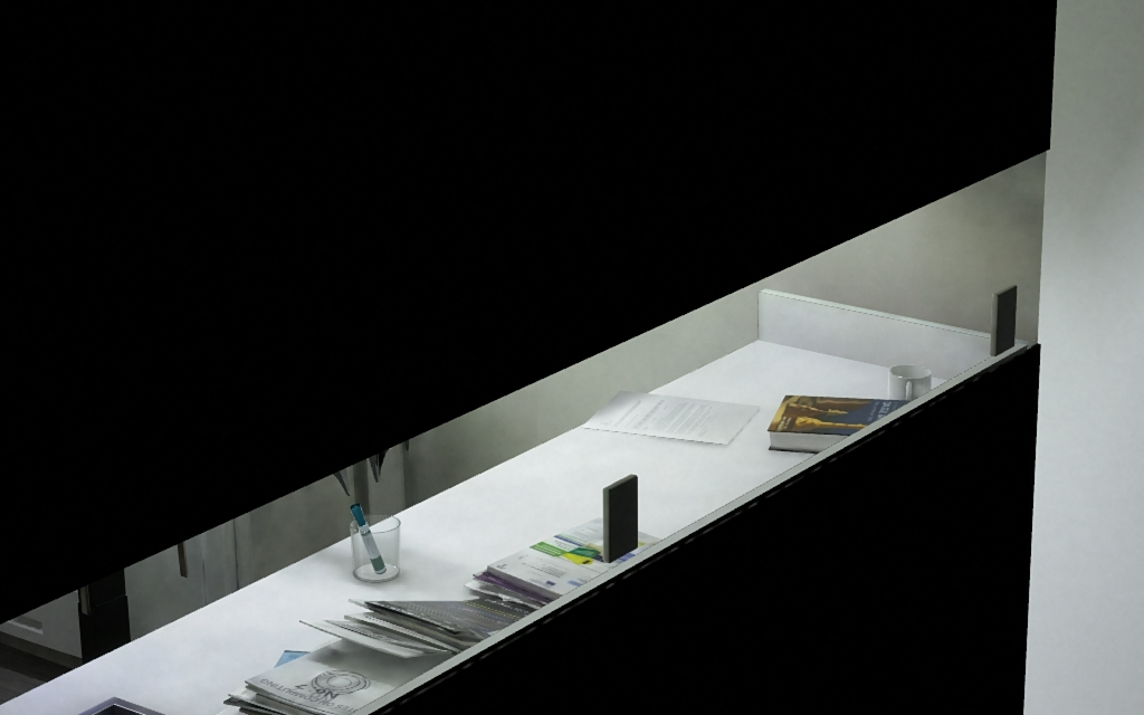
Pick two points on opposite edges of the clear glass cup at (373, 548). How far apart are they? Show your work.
Physical size ≈ 7.8 cm
Edges: (352, 548), (401, 548)
Size in the image = 401 - 352 = 49 px
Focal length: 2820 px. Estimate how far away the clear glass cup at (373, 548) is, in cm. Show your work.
Distance from the camera = focal length · physical size / size in the image = 2820 · 7.8 / 49 = 448.9 cm
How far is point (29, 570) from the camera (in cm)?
323.3
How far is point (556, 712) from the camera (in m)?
4.187
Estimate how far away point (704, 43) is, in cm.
417.7
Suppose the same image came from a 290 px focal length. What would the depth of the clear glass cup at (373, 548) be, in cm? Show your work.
Distance from the camera = focal length · physical size / size in the image = 290 · 7.8 / 49 = 46.2 cm
